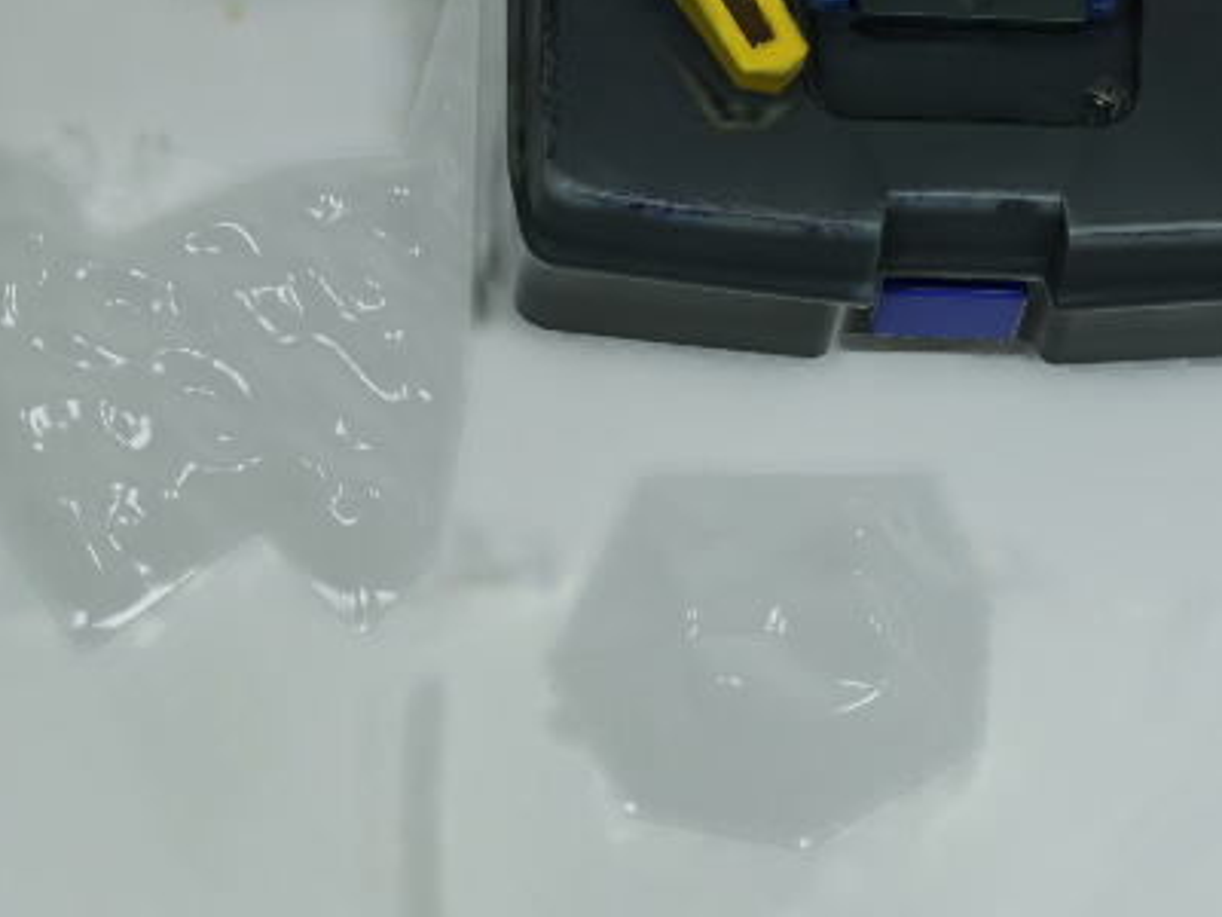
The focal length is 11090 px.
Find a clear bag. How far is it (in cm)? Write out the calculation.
Location: (753, 719)
Opposite edges: (543, 657), (986, 657)
Size in pixels = 986 - 543 = 443 px
Real size ≈ 18.0 cm
Depth = focal length × real size / size in pixels = 11090 × 18.0 / 443 = 450.6 cm
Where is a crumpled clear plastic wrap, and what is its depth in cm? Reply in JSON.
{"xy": [273, 405], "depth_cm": 447.9}
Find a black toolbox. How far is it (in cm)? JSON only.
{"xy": [1092, 224], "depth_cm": 443.8}
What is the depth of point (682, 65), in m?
4.441
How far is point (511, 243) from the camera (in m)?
4.538
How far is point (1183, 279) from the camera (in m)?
4.464
